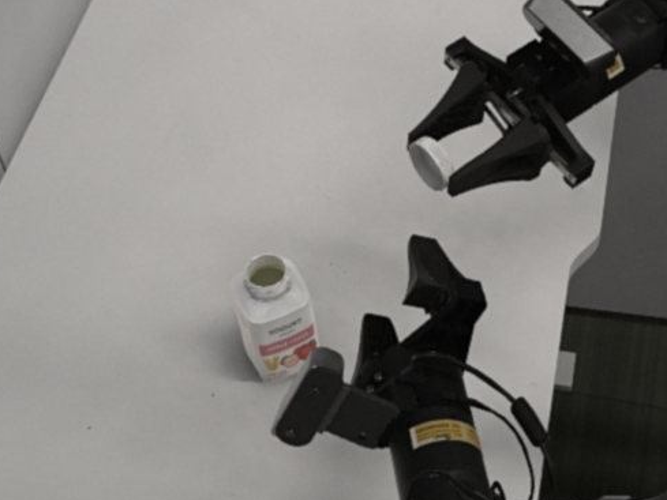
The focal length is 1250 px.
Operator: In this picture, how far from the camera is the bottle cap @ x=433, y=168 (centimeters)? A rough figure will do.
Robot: around 90 cm
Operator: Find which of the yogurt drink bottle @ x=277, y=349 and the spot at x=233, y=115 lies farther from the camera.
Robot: the spot at x=233, y=115
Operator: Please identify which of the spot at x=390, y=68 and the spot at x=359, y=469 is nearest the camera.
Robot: the spot at x=359, y=469
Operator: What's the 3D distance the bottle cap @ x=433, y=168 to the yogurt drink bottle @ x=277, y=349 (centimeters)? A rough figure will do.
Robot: around 25 cm
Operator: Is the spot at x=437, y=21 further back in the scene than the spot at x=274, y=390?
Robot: yes
